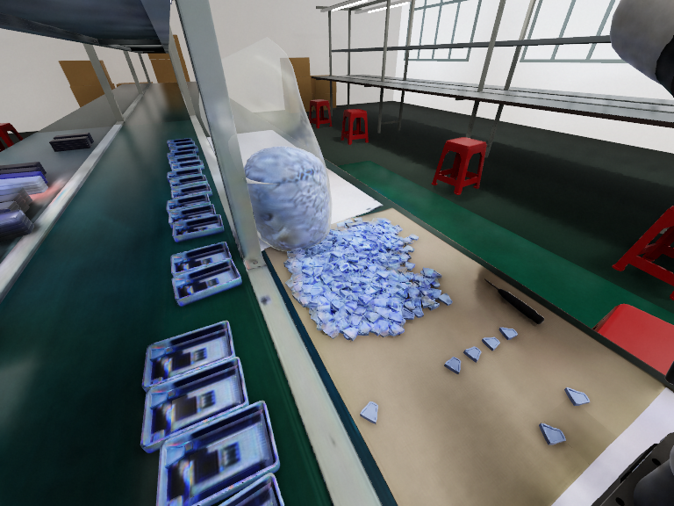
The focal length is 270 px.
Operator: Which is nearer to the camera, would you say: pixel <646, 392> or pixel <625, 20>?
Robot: In the depth comparison of pixel <646, 392> and pixel <625, 20>, the closer one is pixel <625, 20>.
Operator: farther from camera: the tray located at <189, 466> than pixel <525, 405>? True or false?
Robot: False
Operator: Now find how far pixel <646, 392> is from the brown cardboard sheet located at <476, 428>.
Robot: Taking depth into account, the brown cardboard sheet located at <476, 428> and pixel <646, 392> are 23.4 centimetres apart.
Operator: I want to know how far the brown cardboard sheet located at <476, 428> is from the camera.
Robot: Relative to the camera, the brown cardboard sheet located at <476, 428> sits at a depth of 31.3 centimetres.
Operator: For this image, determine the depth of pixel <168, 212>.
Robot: Looking through the camera, pixel <168, 212> is about 74.6 centimetres away.
